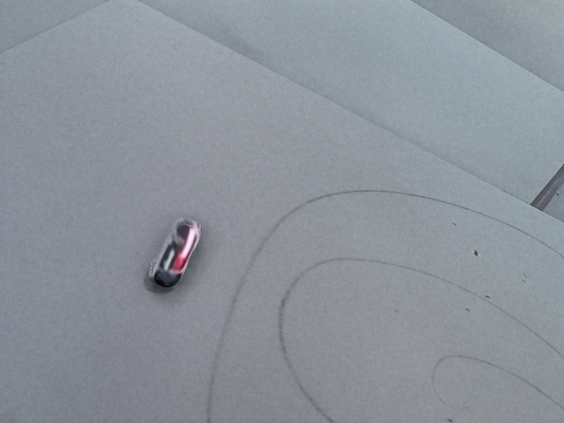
> Could you work out the distance between the surface at [266, 357] and the surface at [535, 32]?
(1) 267 cm
(2) 497 cm
(3) 77 cm
(4) 144 cm
(3)
> Could you work out the distance between the surface at [71, 360] and the surface at [182, 372]?
(1) 17 cm
(2) 2 cm
(3) 4 cm
(4) 8 cm
(4)
> Could you work out the distance between the surface at [548, 409] and the surface at [174, 404]?
(1) 15 cm
(2) 29 cm
(2)
> The surface at [182, 372] vs the surface at [535, 32]: is the first one nearer the camera?
(1) No
(2) Yes
(2)
> Pick the nearer of the surface at [174, 404] and the surface at [548, 409].
(1) the surface at [548, 409]
(2) the surface at [174, 404]
(2)
> Estimate how far from the lens the surface at [71, 360] is.
(1) 26 cm
(2) 18 cm
(3) 39 cm
(3)
> In this image, is the surface at [390, 18] over 100 cm away from the camera?
(1) Yes
(2) No
(2)
